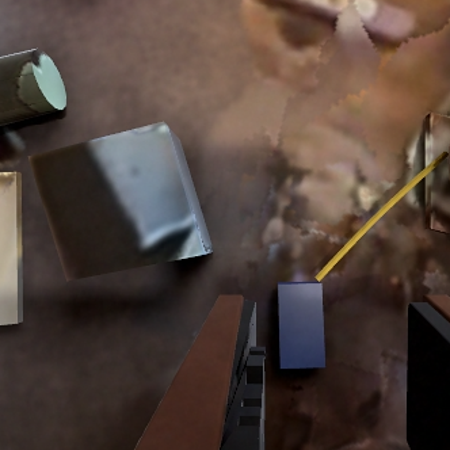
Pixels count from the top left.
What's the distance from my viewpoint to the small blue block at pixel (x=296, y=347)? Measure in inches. 3.3 in
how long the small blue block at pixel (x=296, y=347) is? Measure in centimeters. 1.9 cm
